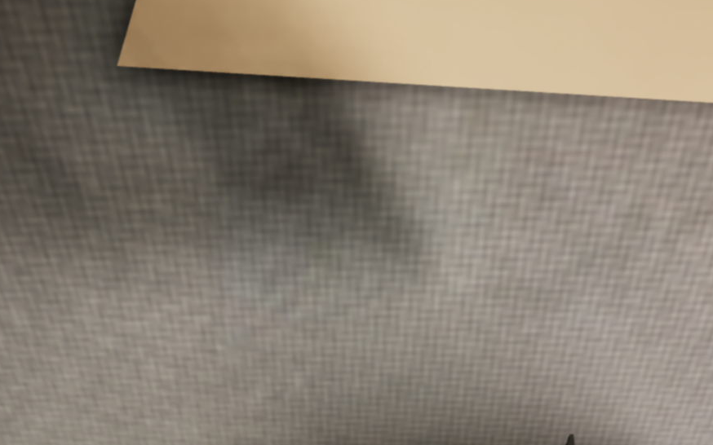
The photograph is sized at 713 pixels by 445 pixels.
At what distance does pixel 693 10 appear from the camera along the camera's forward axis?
9.3 cm

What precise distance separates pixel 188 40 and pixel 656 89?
0.100 m

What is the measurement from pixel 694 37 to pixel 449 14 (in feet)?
0.168

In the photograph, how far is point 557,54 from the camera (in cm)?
9.6

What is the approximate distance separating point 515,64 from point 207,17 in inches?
2.54

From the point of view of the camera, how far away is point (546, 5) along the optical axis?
0.302 feet

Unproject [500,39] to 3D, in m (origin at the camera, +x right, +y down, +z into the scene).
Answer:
(0.030, -0.038, 0.095)

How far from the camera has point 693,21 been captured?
94mm

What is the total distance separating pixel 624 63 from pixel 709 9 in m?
0.018

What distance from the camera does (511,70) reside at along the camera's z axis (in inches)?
3.83

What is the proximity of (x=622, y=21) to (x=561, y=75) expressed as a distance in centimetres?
1.5

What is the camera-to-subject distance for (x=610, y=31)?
0.094 m

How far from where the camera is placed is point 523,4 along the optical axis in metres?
0.092

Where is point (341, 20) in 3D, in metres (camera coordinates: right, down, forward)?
(-0.003, -0.041, 0.093)

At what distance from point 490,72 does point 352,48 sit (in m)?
0.030

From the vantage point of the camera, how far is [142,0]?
0.300 ft

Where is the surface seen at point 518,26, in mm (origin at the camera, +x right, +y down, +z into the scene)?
(33, -40, 94)

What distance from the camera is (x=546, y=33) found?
3.71 inches
